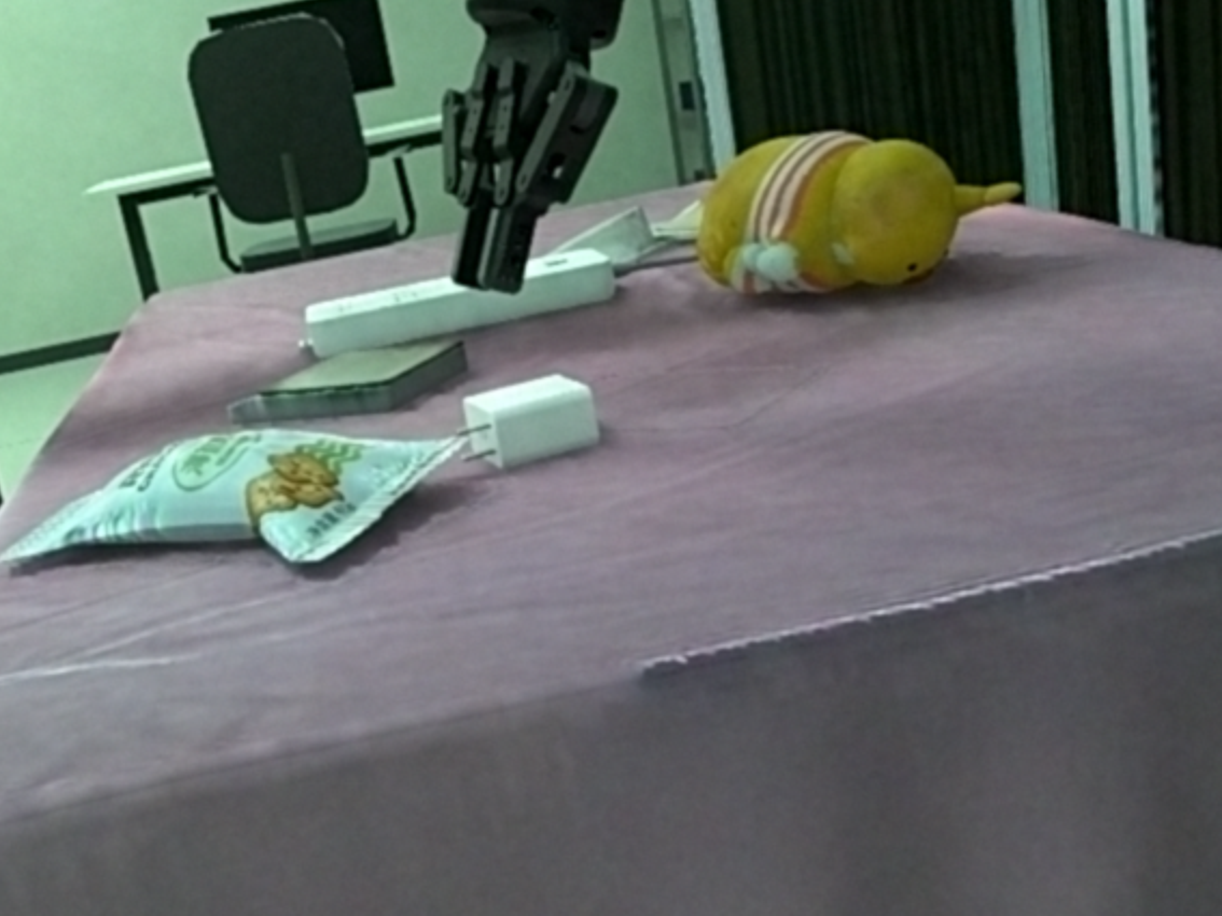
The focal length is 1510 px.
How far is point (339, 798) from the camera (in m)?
0.456
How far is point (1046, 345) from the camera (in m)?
0.742
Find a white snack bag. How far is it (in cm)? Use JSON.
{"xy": [343, 486], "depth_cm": 66.1}
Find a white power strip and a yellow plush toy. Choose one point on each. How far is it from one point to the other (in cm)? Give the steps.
White power strip: pixel (373, 328), depth ≈ 110.6 cm
Yellow plush toy: pixel (822, 210), depth ≈ 92.5 cm
Offset in the image plane ≈ 29.1 cm
Depth offset = 110.6 - 92.5 = 18.1 cm
Straight-line distance = √(offset in the image plane² + depth offset²) = √(29.1² + 18.1²) = 34.3 cm
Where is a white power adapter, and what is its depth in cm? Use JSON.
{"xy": [522, 438], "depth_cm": 71.0}
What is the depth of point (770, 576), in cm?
51.2
